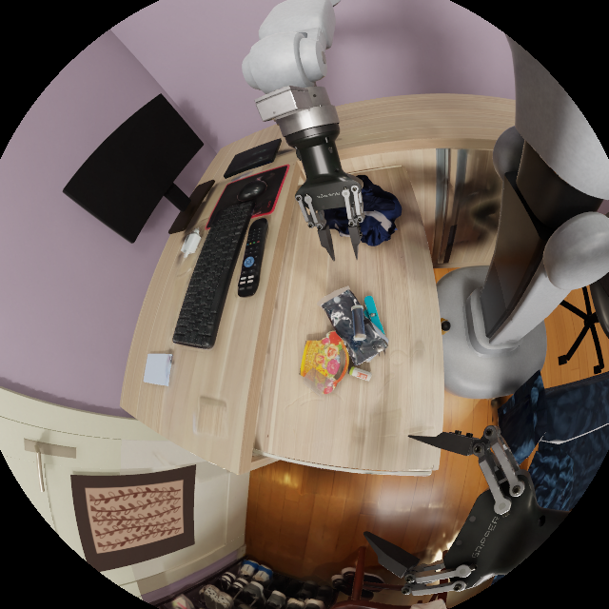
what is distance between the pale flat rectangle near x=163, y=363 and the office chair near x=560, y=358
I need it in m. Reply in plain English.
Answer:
It's about 1.599 m.
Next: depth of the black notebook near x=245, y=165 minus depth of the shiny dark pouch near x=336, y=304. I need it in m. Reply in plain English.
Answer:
The gap is 0.262 m.
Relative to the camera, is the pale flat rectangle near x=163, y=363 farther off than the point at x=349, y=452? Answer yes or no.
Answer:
yes
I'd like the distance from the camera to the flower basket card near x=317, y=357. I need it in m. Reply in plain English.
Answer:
About 0.421 m from the camera.
